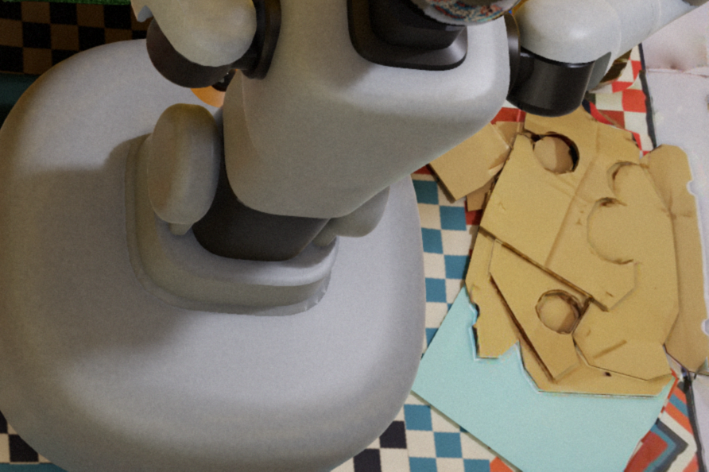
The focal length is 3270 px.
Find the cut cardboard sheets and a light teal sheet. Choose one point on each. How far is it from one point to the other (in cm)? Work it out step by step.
Cut cardboard sheets: pixel (559, 241), depth: about 449.7 cm
Light teal sheet: pixel (467, 381), depth: about 438.0 cm
Gap across the image: about 22.2 cm
Depth gap = 449.7 - 438.0 = 11.7 cm
Straight-line distance = sqrt(gap across the image^2 + depth gap^2) = sqrt(22.2^2 + 11.7^2) = 25.1 cm
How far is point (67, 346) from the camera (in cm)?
394.1
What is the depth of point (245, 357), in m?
3.995
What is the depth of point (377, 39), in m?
3.503
